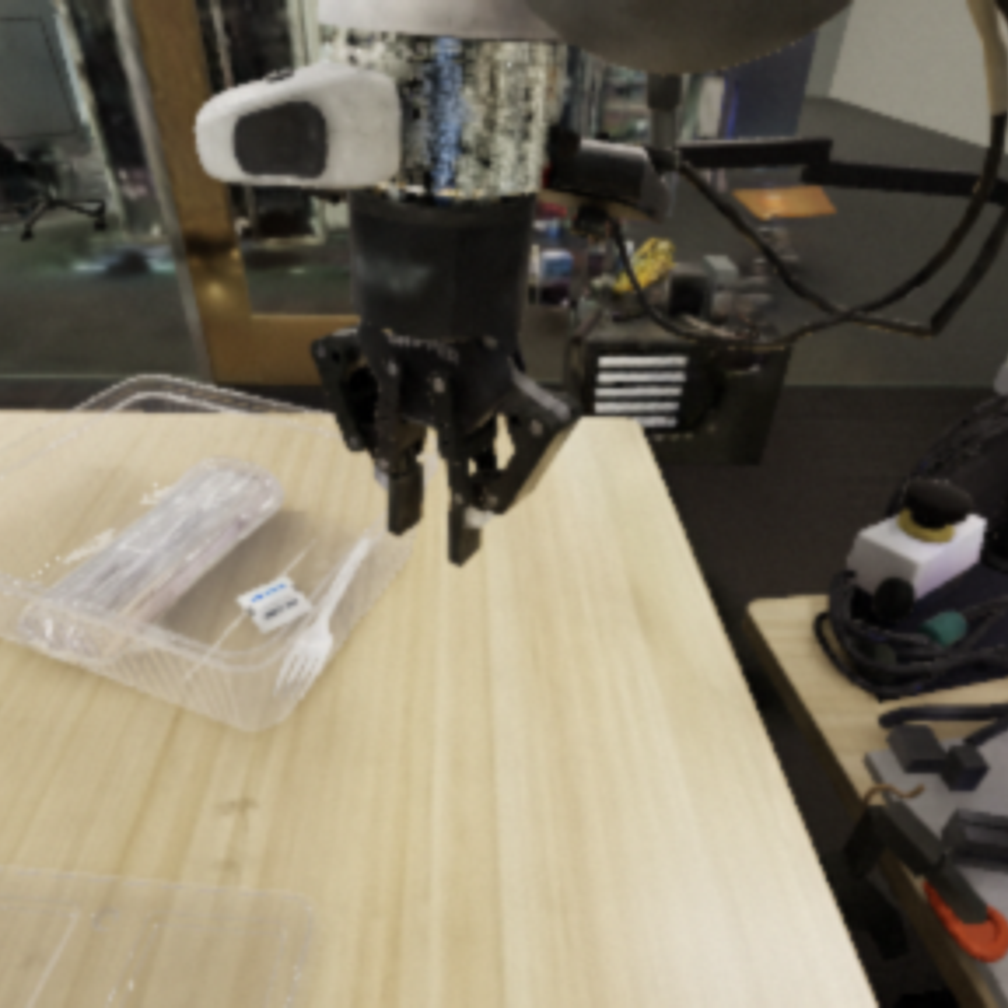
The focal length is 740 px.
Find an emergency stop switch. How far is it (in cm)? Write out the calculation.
Pixel: (939, 554)
Edges: (859, 608), (970, 497)
Size in the image = √((970 - 859)² + (608 - 497)²) = 157 px
Real size ≈ 12.8 cm
Depth = focal length · real size / size in the image = 740 · 12.8 / 157 = 60.3 cm
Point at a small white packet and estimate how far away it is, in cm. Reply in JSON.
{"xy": [271, 610], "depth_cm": 51.0}
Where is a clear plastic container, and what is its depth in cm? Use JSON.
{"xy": [313, 537], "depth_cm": 58.7}
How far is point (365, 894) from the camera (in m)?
0.36
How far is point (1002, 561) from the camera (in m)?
0.73
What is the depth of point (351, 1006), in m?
0.32
